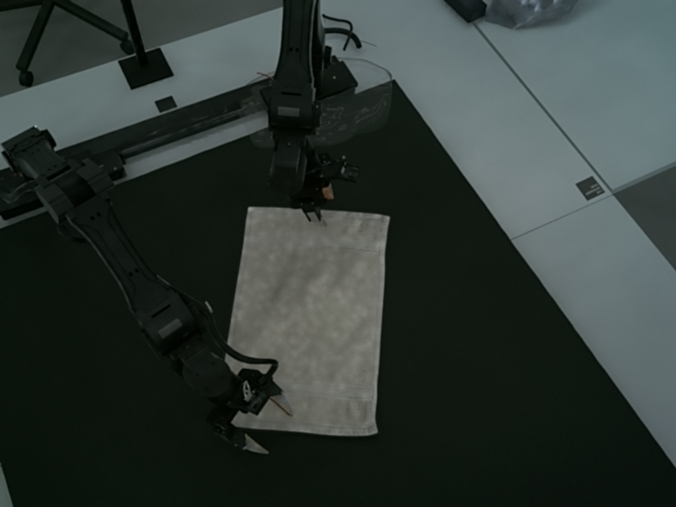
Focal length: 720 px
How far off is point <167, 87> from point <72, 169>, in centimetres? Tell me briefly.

About 55.5 centimetres, straight-line.

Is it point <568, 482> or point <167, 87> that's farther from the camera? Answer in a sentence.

Point <167, 87> is deeper.

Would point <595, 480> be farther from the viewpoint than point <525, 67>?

No

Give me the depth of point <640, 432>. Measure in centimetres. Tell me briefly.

Roughly 123.2 centimetres from the viewpoint.

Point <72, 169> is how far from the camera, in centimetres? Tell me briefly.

108.9 centimetres, roughly.

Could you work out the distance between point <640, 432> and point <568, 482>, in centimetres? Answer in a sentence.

It comes to 16.1 centimetres.

